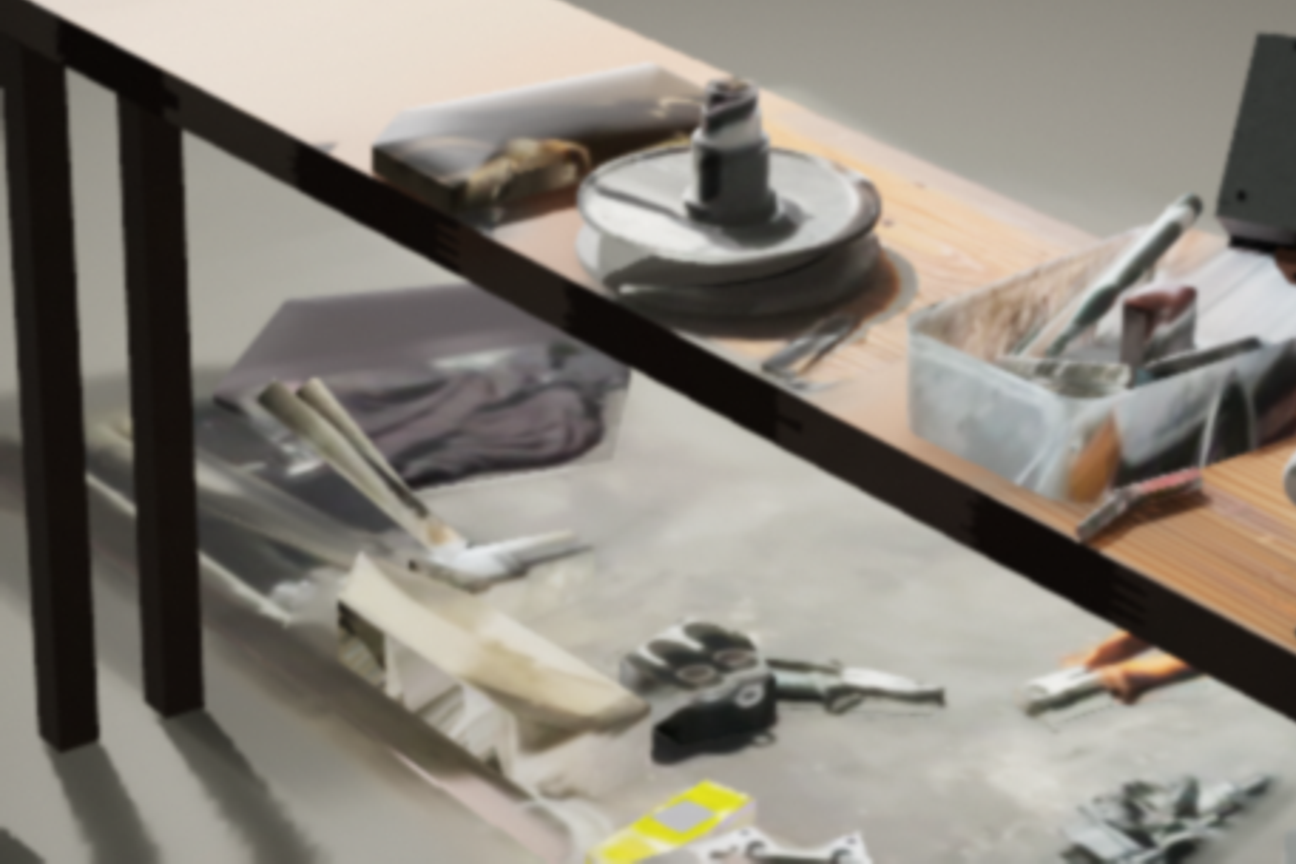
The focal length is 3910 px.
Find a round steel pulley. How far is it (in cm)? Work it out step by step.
Location: (655, 248)
Edges: (577, 194), (880, 194)
Apparent size = 880 - 577 = 303 px
Real size ≈ 14.9 cm
Depth = focal length · real size / apparent size = 3910 · 14.9 / 303 = 192.3 cm
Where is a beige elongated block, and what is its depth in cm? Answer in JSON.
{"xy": [524, 726], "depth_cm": 259.2}
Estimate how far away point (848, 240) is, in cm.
187.8
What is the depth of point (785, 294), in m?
1.87
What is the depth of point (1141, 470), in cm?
169.3
